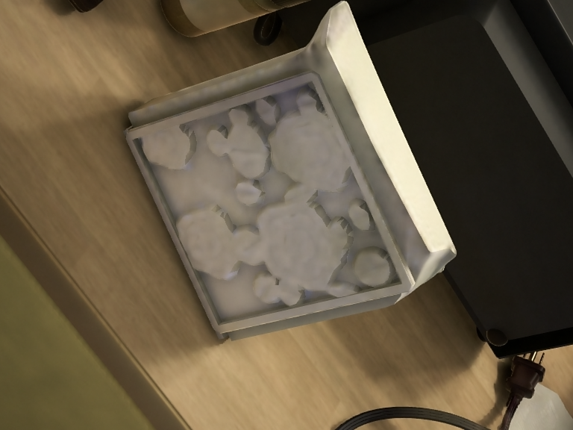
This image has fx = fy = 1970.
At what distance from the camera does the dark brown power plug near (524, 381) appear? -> 1.44 m
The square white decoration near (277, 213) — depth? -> 1.16 m
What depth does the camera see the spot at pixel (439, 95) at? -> 1.26 m
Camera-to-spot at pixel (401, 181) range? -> 1.11 m
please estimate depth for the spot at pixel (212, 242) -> 1.20 m
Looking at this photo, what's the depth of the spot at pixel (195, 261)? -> 1.22 m
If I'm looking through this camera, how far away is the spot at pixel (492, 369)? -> 1.44 m
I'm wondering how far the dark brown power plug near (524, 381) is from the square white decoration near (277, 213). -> 0.35 m
